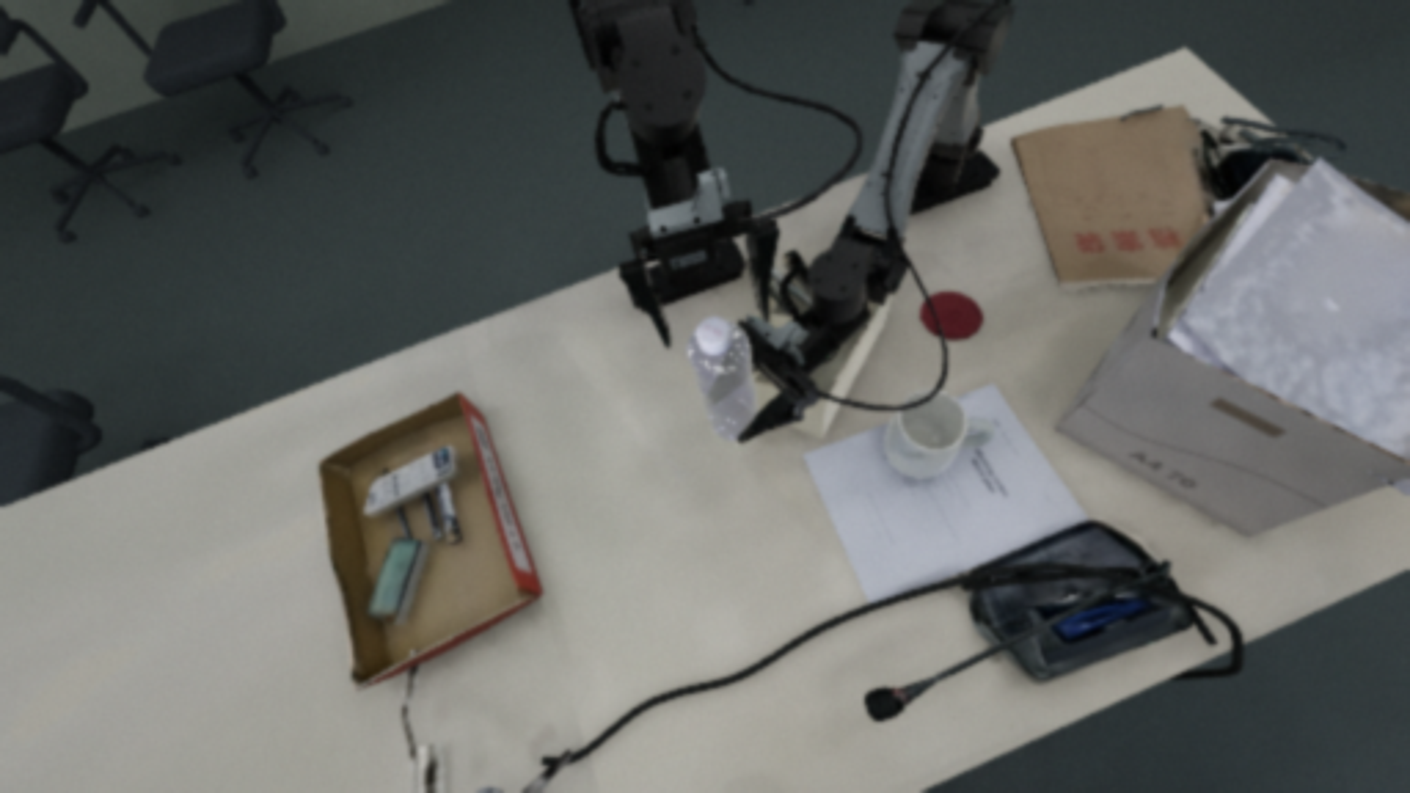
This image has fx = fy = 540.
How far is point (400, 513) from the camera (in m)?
0.797
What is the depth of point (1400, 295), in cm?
54.6
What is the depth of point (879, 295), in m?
0.612
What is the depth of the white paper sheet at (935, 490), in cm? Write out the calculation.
True span: about 29.2 cm
Opposite edges: (837, 532), (1037, 448)
Span in the image = sqrt((1037 - 837)^2 + (532 - 448)^2) = 217 px
Depth = focal length * true span / span in the image = 540 * 29.2 / 217 = 72.7 cm
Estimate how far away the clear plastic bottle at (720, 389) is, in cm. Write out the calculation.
True span: about 5.3 cm
Opposite edges: (700, 394), (754, 381)
Span in the image = sqrt((754 - 700)^2 + (394 - 381)^2) = 56 px
Depth = focal length * true span / span in the image = 540 * 5.3 / 56 = 51.1 cm
